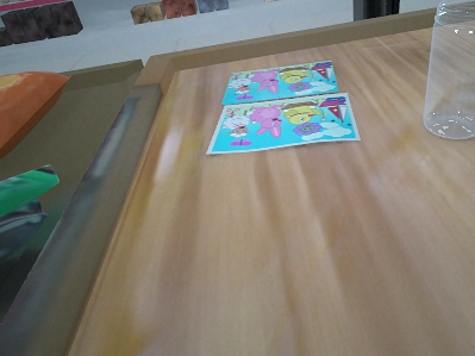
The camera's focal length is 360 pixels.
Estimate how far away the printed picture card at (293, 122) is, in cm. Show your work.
Actual size ≈ 15.7 cm
Edges: (214, 131), (353, 116)
Apparent size = √((353 - 214)² + (131 - 116)²) = 140 px
Depth = focal length × actual size / apparent size = 360 × 15.7 / 140 = 40.4 cm
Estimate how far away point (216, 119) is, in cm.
43.9
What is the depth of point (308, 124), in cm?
39.6
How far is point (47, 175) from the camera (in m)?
0.35
